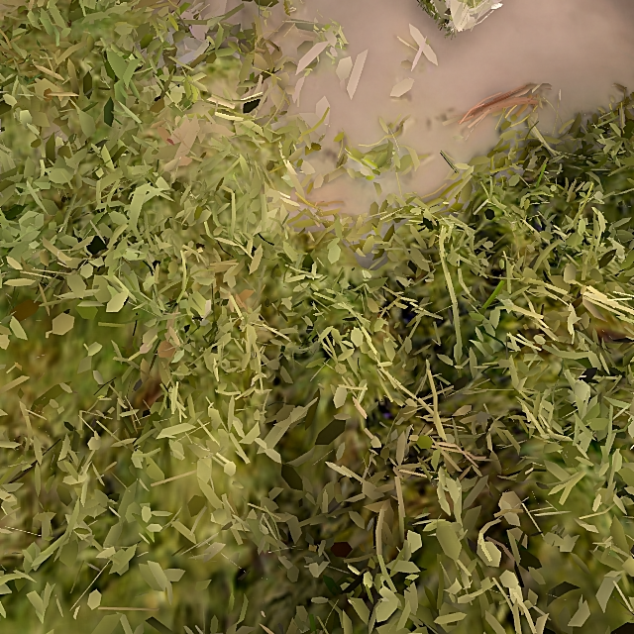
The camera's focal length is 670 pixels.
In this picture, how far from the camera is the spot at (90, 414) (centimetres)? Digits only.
36.5
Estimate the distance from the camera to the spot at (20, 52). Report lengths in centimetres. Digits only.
39.0
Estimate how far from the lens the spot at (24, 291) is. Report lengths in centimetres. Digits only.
36.2
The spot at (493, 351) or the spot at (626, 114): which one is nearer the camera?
spot at (493, 351)
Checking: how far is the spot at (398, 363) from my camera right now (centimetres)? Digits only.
36.9
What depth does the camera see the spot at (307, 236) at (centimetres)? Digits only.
40.6
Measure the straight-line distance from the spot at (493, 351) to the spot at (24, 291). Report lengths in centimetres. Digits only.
25.5
